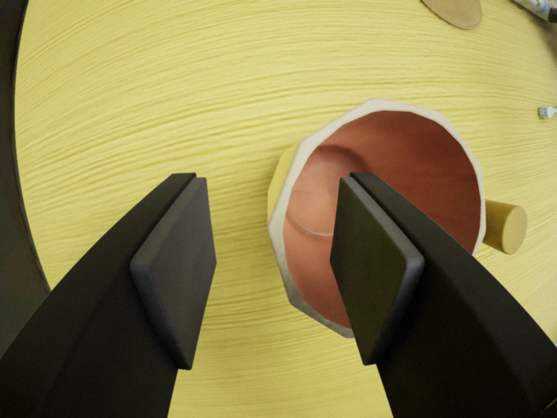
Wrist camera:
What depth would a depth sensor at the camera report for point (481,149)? 16.9 cm
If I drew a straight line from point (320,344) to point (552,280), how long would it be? 37.8 cm
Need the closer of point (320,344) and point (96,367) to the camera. Point (96,367)
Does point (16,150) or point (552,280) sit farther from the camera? Point (552,280)
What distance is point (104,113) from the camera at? 15.2 cm
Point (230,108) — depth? 15.7 cm
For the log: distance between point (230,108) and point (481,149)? 21.2 cm
